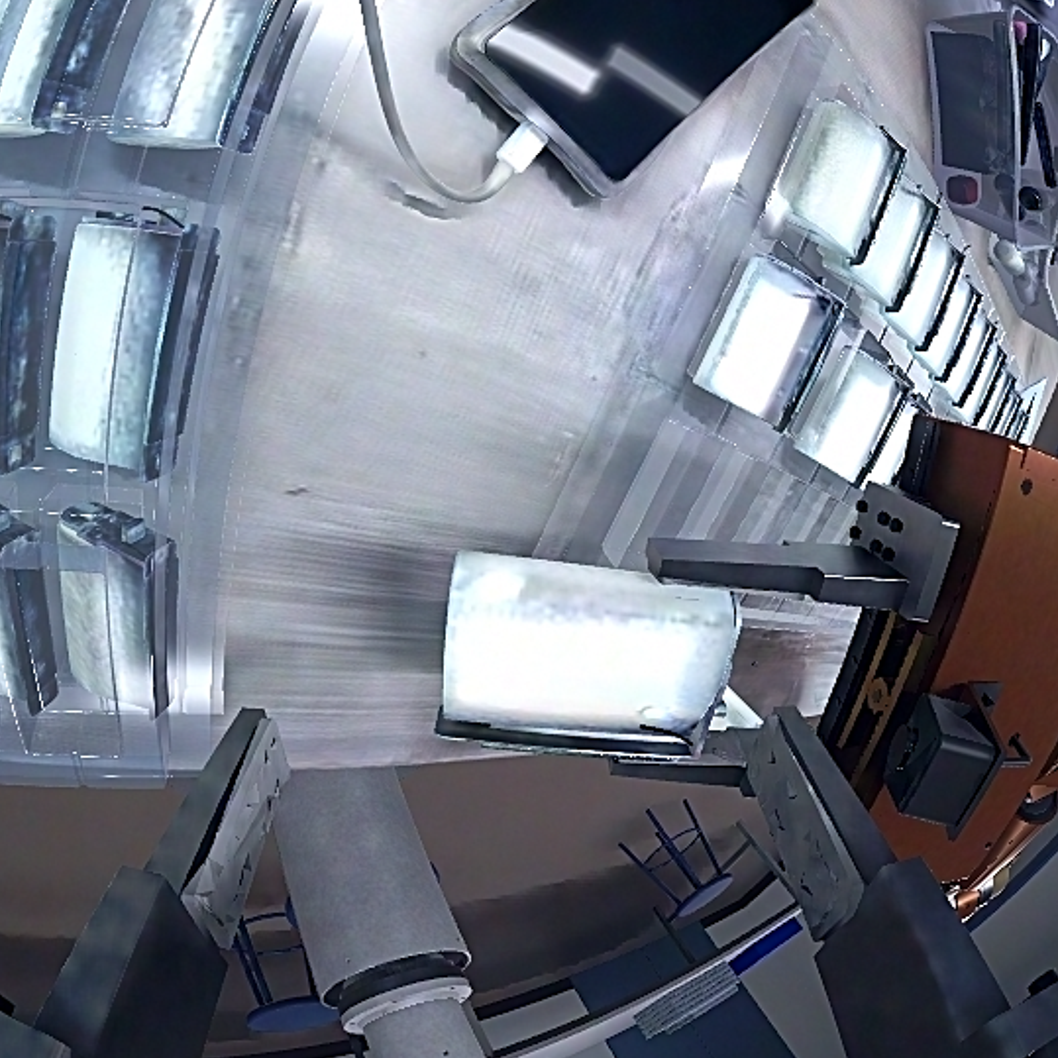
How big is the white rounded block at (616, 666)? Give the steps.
Real span: about 6.8 cm
Endpoints: (445, 645), (728, 680)
Apparent span = sqrt((728 - 445)^2 + (680 - 645)^2) = 285 px
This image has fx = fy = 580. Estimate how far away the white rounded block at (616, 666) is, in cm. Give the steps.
Distance = focal length * real span / apparent span = 580 * 6.8 / 285 = 13.8 cm
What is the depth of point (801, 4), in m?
0.130
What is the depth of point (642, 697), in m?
0.136
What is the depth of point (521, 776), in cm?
180.2
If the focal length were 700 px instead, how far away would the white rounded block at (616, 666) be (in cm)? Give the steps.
Distance = focal length * real span / apparent span = 700 * 6.8 / 285 = 16.7 cm
